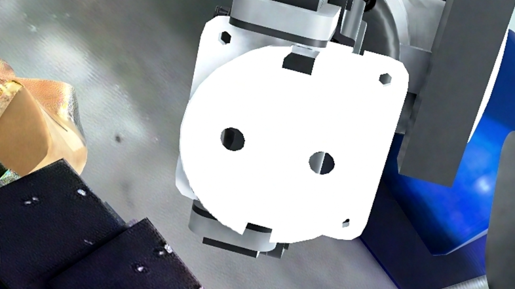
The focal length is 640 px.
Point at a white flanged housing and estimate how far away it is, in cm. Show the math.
Position in the image: (238, 182)
Edge pixels: (184, 113), (385, 163)
Apparent size = √((385 − 184)² + (163 − 113)²) = 207 px
Physical size ≈ 4.7 cm
Depth = focal length × physical size ÷ apparent size = 640 × 4.7 ÷ 207 = 14.5 cm
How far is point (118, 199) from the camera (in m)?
1.860
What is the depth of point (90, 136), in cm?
193.1
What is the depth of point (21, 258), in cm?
46.6
